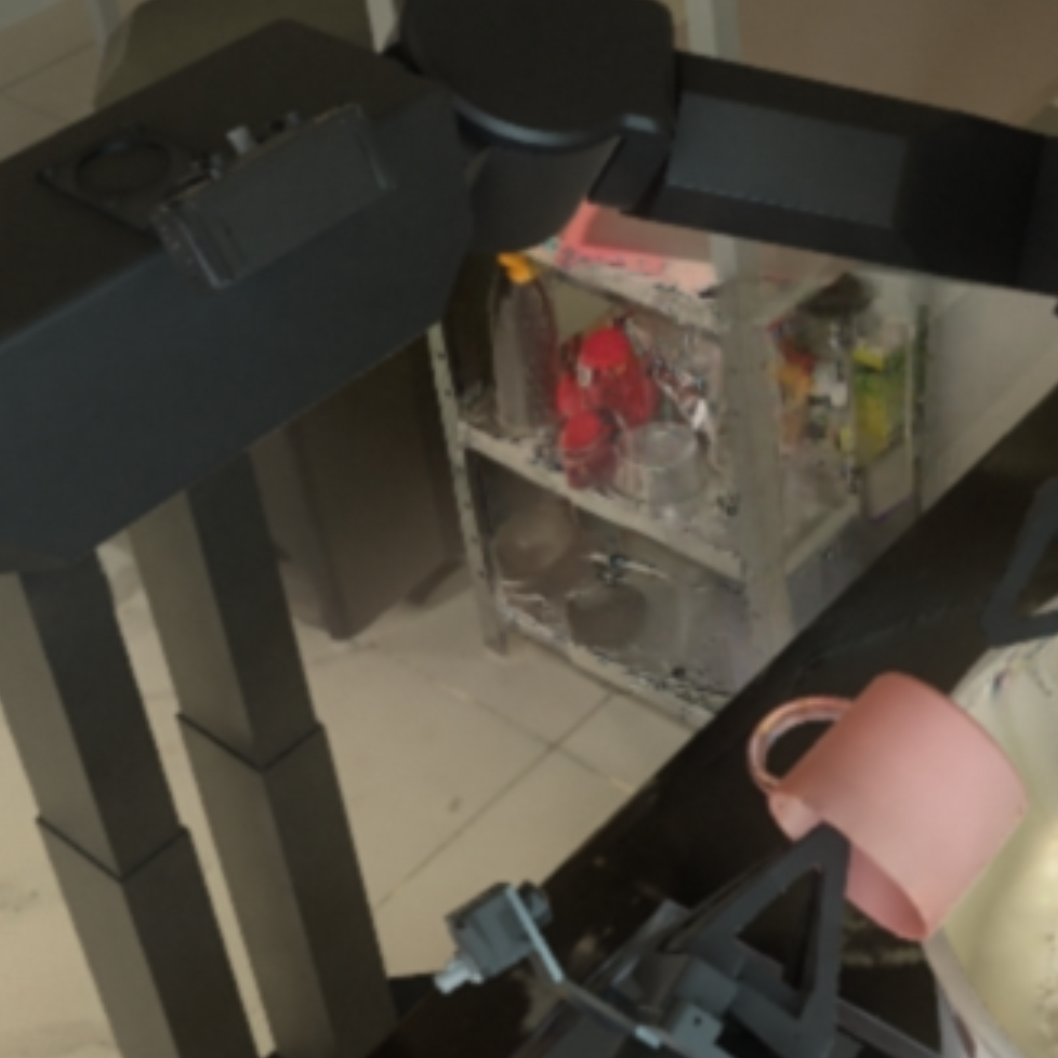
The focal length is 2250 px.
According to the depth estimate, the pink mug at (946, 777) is 80.4 centimetres from the camera.
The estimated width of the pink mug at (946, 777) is 6.3 centimetres.
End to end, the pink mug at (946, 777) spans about 10.0 centimetres.
